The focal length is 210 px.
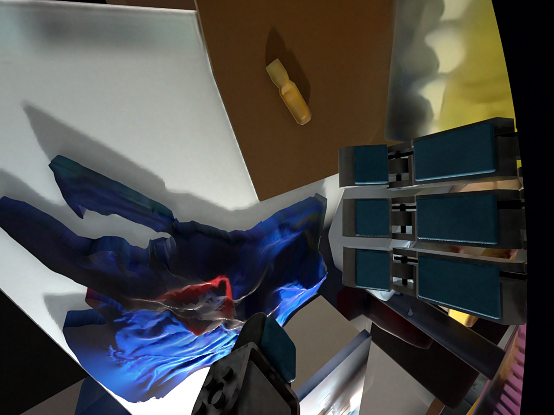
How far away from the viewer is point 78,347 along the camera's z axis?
0.163 m

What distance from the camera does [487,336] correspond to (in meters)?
0.341

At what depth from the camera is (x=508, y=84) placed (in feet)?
0.613

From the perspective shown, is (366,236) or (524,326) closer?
(366,236)

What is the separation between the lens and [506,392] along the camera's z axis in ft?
0.681

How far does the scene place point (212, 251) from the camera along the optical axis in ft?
0.623

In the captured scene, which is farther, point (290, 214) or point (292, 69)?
point (290, 214)

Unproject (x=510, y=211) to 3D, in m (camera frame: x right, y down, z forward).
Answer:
(0.103, 0.002, 0.092)

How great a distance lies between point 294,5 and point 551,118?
9.00 inches

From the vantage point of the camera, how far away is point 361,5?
0.211 meters

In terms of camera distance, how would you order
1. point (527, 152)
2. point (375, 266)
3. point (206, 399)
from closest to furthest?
point (527, 152) < point (206, 399) < point (375, 266)

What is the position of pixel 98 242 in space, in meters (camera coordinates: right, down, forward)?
(-0.133, 0.026, 0.156)

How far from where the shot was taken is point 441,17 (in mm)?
210

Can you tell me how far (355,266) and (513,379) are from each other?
0.743 ft

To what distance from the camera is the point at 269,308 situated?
22.6 cm

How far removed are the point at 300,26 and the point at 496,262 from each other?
0.720ft

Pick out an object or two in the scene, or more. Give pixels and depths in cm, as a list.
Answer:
- blue garment (163, 325): 18.7 cm

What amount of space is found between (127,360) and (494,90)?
420 millimetres
